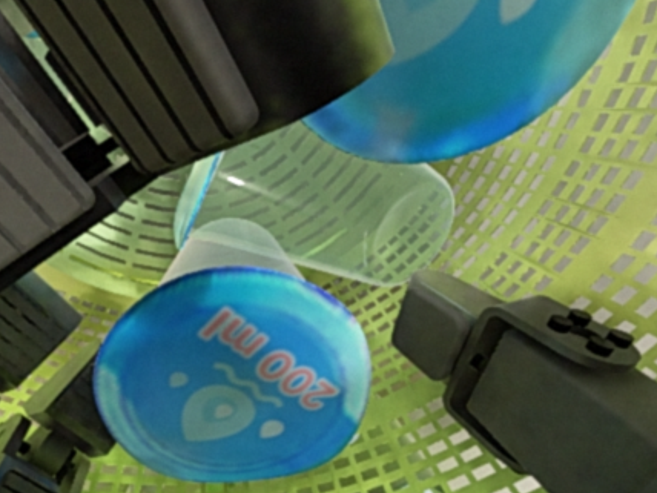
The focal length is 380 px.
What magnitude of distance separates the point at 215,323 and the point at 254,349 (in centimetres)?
1.2

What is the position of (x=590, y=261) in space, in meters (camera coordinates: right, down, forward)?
(0.069, 0.006, 0.120)

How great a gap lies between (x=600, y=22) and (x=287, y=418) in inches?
4.10

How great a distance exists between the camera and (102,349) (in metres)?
0.08

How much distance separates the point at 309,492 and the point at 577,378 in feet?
0.40

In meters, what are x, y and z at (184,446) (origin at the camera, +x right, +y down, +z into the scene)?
(-0.040, 0.055, 0.094)

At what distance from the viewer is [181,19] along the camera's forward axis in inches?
0.91

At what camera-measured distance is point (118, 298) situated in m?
0.16

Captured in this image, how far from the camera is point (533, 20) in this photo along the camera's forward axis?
3.05 inches

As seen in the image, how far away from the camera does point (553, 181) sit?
0.14 m

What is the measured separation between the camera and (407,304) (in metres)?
0.10

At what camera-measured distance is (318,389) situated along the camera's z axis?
9.7 cm

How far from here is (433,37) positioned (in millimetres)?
74

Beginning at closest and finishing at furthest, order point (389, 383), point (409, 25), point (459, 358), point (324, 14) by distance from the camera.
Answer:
point (324, 14)
point (409, 25)
point (459, 358)
point (389, 383)

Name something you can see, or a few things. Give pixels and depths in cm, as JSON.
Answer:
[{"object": "blue lidded water cup", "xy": [252, 410], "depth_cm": 9.4}]

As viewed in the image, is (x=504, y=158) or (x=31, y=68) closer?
(x=31, y=68)

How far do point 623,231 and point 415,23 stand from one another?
0.08m
